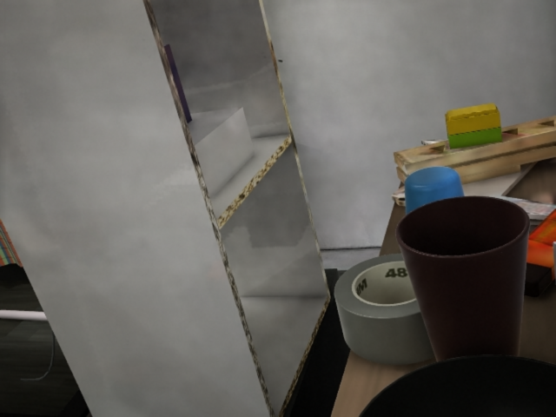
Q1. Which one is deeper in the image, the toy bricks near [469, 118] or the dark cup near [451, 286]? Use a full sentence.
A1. Of the pair the dark cup near [451, 286] and the toy bricks near [469, 118], the one farther out is the toy bricks.

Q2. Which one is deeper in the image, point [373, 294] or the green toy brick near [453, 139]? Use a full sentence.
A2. Of the pair the green toy brick near [453, 139] and point [373, 294], the one farther out is the green toy brick near [453, 139].

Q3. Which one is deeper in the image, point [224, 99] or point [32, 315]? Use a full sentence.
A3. Of the pair point [32, 315] and point [224, 99], the one farther out is point [32, 315].

